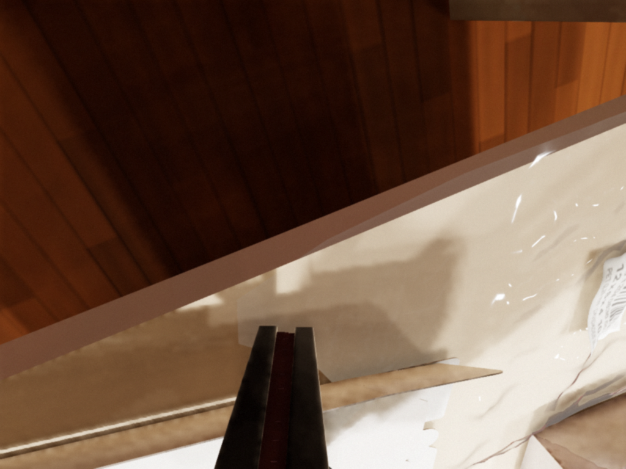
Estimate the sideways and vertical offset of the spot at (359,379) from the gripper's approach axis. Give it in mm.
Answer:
Right by 24 millimetres, down by 34 millimetres
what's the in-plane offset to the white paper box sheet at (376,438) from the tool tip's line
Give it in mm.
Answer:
Right by 35 millimetres, down by 79 millimetres
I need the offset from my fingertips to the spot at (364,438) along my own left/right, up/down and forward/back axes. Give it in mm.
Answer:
Right by 29 millimetres, down by 77 millimetres, forward by 42 millimetres
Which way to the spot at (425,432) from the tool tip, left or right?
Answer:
Right
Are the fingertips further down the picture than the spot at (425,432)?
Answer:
No
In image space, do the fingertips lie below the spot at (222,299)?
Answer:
Yes
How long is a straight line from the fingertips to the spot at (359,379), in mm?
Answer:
~52 millimetres
